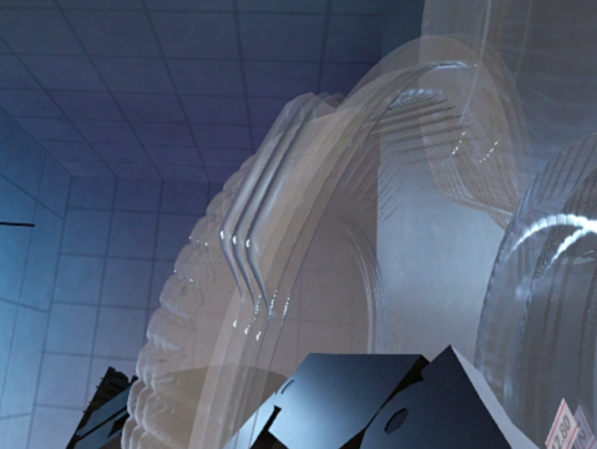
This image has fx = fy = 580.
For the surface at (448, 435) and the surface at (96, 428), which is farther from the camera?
the surface at (96, 428)
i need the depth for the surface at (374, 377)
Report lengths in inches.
3.5 inches
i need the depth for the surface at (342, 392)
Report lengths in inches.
3.8 inches
